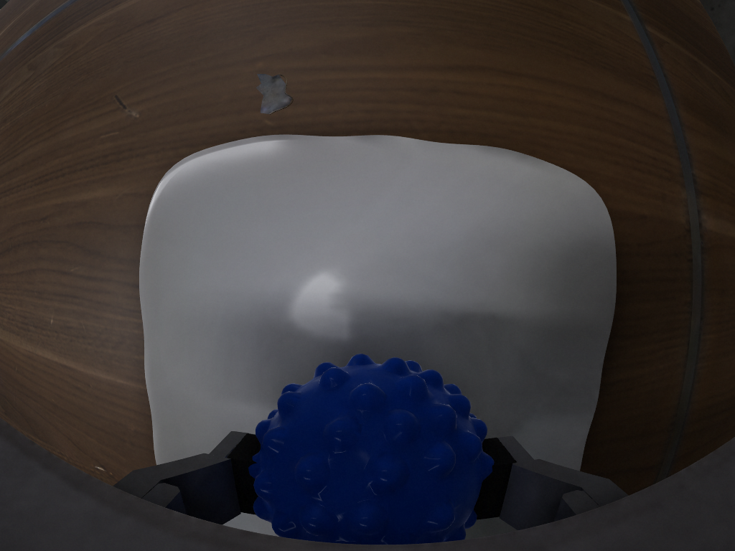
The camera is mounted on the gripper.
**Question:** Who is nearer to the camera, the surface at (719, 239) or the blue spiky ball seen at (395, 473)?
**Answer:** blue spiky ball seen at (395, 473)

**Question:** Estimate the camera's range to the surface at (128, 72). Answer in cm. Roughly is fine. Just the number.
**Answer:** 14

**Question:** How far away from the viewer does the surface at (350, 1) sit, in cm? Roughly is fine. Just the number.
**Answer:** 14

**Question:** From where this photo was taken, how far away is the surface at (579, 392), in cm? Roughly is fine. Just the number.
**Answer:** 12

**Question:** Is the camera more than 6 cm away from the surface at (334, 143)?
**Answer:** Yes.

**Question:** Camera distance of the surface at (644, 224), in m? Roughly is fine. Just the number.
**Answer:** 0.13

